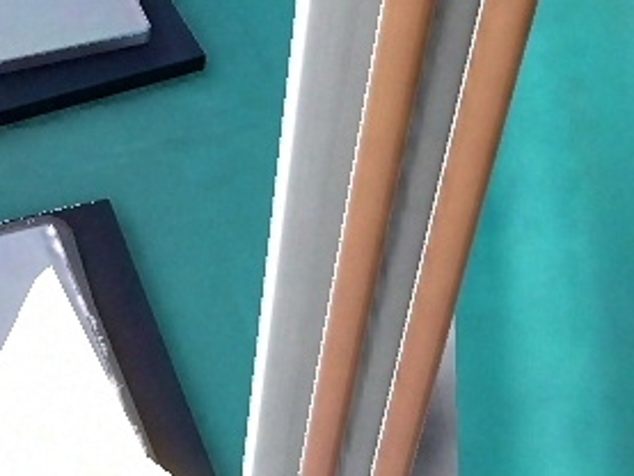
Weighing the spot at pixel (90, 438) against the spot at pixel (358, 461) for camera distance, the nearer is the spot at pixel (358, 461).
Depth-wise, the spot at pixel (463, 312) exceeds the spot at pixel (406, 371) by 0.698 m.
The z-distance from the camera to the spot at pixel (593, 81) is 1.135 m.
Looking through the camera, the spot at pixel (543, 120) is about 1.105 m away.
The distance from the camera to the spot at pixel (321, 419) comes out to 0.311 m.
